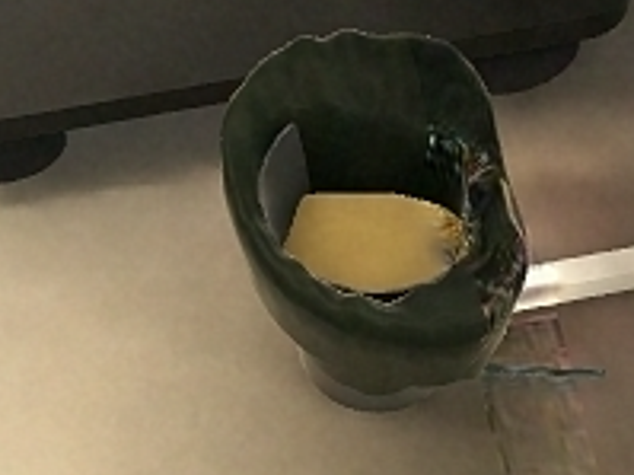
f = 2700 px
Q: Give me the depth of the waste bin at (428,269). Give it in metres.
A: 2.19
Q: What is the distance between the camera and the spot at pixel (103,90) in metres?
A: 2.38
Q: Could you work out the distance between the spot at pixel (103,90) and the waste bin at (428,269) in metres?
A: 0.37
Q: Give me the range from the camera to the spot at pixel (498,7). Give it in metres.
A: 2.42
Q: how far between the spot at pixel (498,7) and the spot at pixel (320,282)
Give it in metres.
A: 0.42
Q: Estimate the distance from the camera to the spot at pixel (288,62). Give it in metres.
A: 2.22
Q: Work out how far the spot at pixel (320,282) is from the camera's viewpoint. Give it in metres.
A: 2.11
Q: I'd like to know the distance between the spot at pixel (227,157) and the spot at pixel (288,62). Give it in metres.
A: 0.11
